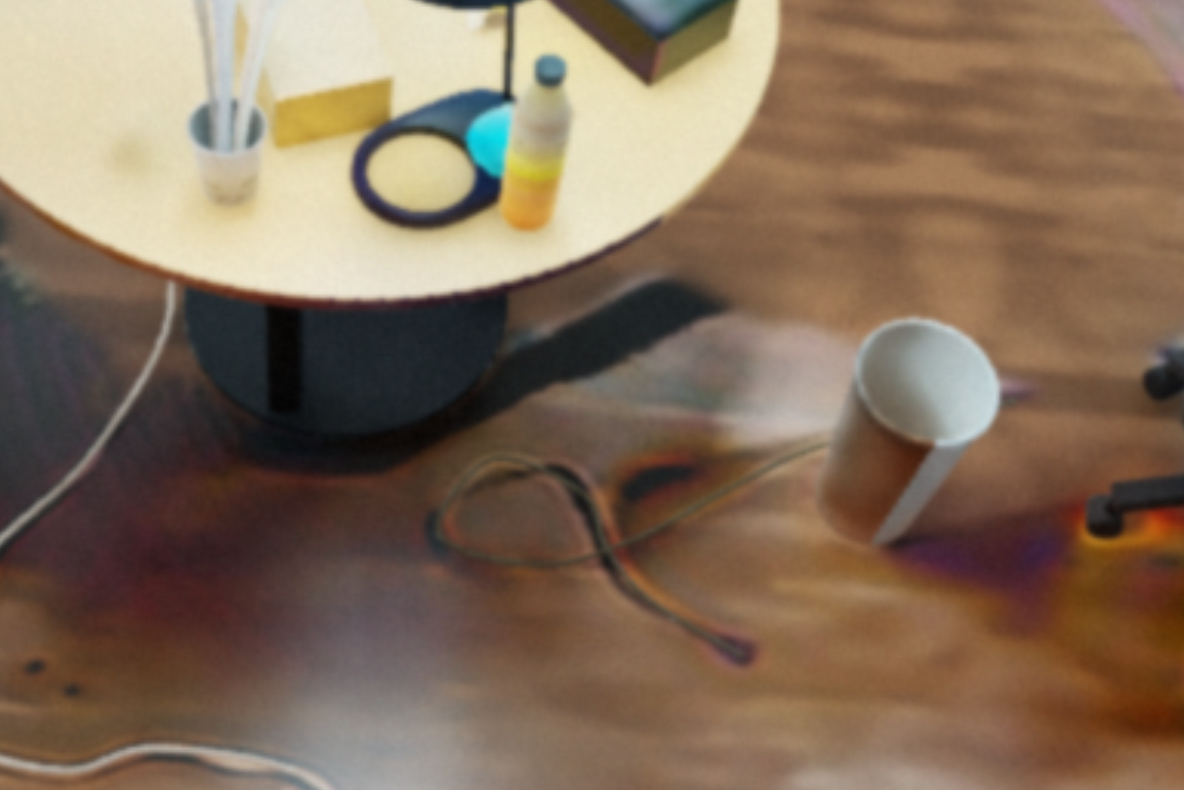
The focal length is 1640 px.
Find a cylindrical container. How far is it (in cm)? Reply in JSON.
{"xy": [871, 474], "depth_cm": 224.6}
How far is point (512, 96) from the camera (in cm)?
183.2
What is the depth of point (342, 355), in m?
2.449
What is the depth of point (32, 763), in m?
2.025
